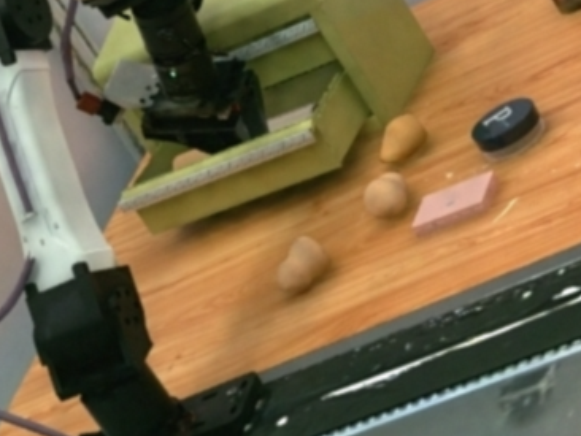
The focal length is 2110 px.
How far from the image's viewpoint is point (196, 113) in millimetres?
2043

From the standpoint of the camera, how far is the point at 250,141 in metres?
2.045

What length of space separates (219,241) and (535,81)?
1.169 feet

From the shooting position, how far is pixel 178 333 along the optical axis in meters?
1.964

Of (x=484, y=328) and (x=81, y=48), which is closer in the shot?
(x=484, y=328)

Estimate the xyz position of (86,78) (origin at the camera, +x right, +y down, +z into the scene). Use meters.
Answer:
(-0.242, -0.165, 2.492)

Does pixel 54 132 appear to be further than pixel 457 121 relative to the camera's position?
No

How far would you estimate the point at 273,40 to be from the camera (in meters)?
2.085

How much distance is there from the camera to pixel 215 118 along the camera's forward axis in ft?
6.759

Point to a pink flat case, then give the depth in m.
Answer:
(430, 218), 1.834 m

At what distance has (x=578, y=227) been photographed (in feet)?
5.543

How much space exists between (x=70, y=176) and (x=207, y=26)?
1.305 feet

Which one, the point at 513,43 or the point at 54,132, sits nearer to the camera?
the point at 54,132

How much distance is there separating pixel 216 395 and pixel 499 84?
479mm

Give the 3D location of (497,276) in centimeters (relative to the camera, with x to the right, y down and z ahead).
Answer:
(16.7, 4.7, 169.8)

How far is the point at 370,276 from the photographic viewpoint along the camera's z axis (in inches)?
72.14

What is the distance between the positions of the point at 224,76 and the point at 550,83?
32.3 centimetres

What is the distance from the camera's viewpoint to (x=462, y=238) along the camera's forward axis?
1793 millimetres
